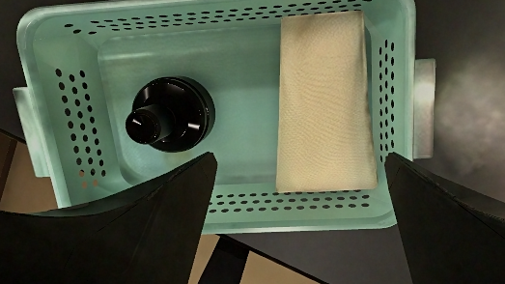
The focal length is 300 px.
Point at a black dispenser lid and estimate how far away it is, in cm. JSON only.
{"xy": [155, 124], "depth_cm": 21.1}
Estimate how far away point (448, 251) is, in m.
0.090
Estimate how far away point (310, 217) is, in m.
0.237
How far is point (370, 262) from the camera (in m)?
0.303
